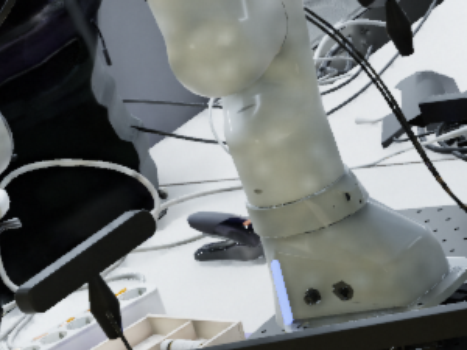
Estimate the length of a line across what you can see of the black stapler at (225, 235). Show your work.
Real size ≈ 6.1 cm
Endpoints: (225, 213), (225, 259)
Size in pixels = 259 - 213 = 46 px
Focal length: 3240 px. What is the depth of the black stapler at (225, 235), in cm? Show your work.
Distance from the camera = focal length × real size / size in pixels = 3240 × 6.1 / 46 = 429.7 cm
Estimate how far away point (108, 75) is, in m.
4.657
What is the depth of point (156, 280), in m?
4.232
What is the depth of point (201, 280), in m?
4.166
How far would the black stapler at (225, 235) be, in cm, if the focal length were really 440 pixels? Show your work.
Distance from the camera = focal length × real size / size in pixels = 440 × 6.1 / 46 = 58.3 cm
